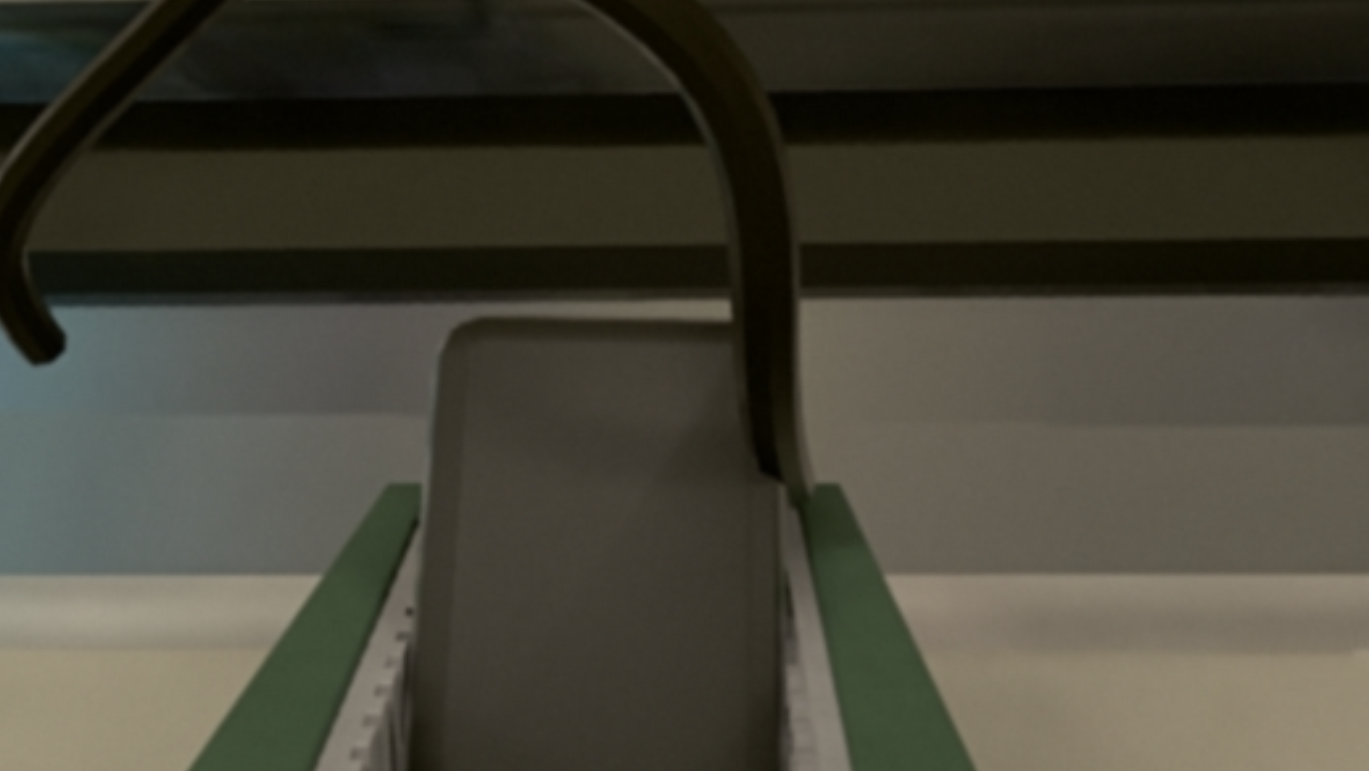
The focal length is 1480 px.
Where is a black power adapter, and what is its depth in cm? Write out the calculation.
Pixel: (655, 502)
Edges: (414, 582), (785, 582)
Apparent span = 785 - 414 = 371 px
Physical span ≈ 2.9 cm
Depth = focal length * physical span / apparent span = 1480 * 2.9 / 371 = 11.6 cm
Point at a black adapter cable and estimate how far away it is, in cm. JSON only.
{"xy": [673, 46], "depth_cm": 9.1}
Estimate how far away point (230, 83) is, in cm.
35.2
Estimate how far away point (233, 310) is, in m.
0.37
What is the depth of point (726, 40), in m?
0.09
